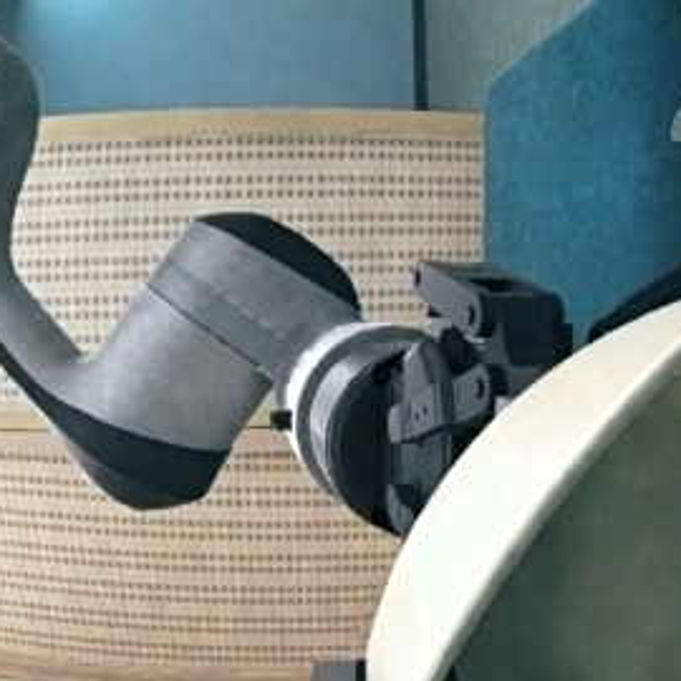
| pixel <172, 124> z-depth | 0.91 m |
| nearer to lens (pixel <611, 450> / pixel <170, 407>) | pixel <611, 450> |
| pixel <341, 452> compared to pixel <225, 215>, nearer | pixel <341, 452> |
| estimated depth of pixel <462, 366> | 0.21 m |
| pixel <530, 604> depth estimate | 0.11 m |
